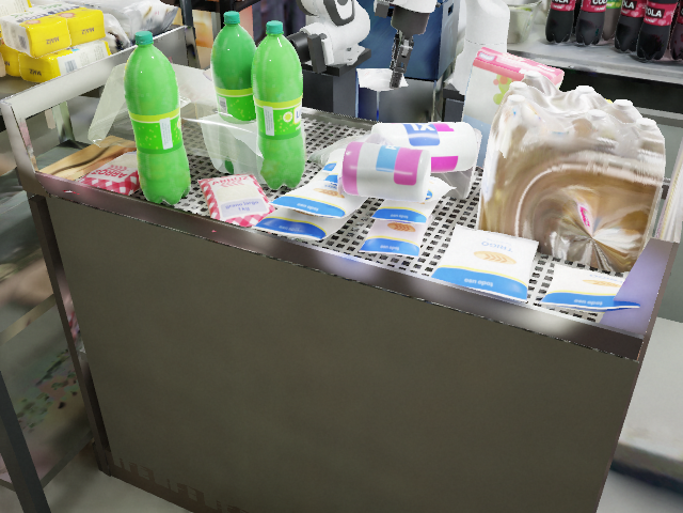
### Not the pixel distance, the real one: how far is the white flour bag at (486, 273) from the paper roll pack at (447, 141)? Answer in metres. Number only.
0.29

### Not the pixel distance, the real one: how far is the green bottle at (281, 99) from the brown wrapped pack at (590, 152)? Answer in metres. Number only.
0.59

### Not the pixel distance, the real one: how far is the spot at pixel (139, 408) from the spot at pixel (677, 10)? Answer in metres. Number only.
2.33

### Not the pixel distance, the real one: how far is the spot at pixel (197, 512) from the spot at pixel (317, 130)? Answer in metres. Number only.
1.06

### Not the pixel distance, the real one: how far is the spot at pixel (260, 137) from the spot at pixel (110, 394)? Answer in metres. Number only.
0.81

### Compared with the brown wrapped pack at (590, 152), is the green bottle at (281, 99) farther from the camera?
yes

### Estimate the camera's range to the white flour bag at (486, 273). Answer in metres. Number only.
1.20

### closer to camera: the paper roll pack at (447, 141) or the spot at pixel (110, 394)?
paper roll pack at (447, 141)

